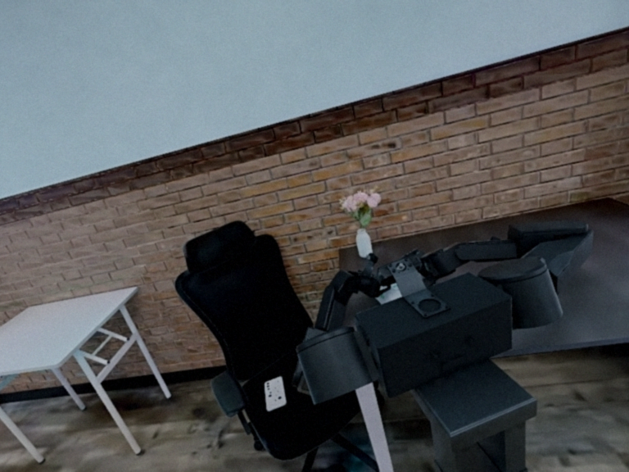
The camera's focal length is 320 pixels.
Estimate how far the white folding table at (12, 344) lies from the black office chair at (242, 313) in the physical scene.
around 1.21 metres
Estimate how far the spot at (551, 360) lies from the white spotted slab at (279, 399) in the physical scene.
around 1.39 metres
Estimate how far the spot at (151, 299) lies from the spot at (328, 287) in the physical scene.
around 1.36 metres
